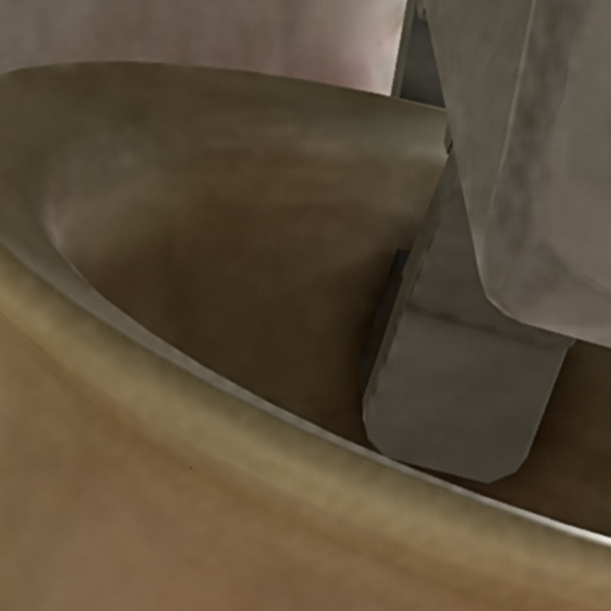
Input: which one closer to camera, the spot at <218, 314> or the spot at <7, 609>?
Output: The spot at <7, 609> is in front.
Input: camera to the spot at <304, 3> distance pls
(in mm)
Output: Its depth is about 995 mm.
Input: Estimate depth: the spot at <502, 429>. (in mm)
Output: Roughly 579 mm from the viewpoint.
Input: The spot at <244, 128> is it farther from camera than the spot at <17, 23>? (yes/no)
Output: No.
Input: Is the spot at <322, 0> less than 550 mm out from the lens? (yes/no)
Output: No.
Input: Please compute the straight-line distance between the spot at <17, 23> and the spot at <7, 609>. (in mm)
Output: 498 mm or so.
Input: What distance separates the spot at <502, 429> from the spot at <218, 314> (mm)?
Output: approx 33 mm
